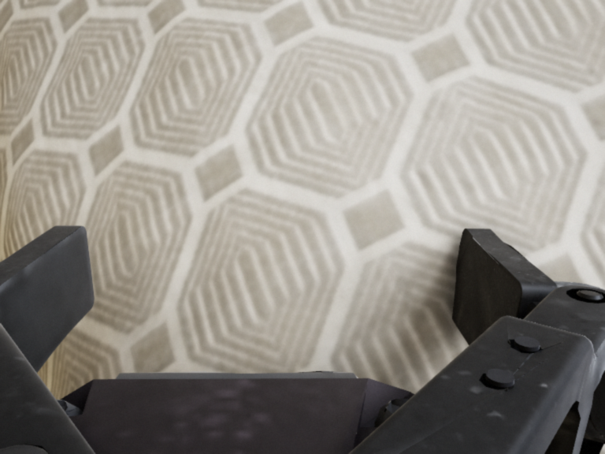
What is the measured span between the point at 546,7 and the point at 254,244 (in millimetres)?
100

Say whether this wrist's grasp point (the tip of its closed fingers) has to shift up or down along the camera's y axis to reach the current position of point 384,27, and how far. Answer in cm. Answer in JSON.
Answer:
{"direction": "up", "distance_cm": 6.2}

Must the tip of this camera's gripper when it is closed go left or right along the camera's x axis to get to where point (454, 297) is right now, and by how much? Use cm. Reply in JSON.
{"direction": "right", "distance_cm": 4.3}

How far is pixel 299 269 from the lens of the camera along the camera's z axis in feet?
0.413

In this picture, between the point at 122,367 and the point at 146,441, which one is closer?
the point at 146,441

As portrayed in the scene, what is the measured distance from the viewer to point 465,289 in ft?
0.376

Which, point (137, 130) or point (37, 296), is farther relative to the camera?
point (137, 130)

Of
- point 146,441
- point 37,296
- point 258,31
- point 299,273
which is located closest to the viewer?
point 146,441

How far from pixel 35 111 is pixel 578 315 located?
6.99 inches

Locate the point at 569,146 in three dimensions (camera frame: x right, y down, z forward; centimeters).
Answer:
(6.7, -2.0, 13.0)

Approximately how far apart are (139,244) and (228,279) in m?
0.030

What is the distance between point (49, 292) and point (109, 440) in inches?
2.53

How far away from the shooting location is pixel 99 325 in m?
0.144

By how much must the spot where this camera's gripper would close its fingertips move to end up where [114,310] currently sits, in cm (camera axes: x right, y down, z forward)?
(-4.4, 1.6, 0.6)

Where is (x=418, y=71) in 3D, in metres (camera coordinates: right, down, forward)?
(0.030, -0.041, 0.136)

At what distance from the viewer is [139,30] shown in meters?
0.169

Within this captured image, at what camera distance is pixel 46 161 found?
170 mm

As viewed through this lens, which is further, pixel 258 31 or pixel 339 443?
pixel 258 31

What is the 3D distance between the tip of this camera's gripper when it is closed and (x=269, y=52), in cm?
5.7

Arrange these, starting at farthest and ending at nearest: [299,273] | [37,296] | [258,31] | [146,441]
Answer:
[258,31] → [299,273] → [37,296] → [146,441]

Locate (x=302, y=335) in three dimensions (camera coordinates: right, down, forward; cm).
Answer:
(0.0, 2.6, 12.3)

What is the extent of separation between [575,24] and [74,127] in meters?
0.150

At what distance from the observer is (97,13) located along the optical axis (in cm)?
18.0

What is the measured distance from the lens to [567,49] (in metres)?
0.136

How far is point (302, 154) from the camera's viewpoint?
0.437 feet

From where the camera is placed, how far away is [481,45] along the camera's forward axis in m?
0.137

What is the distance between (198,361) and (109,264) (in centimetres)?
4.0
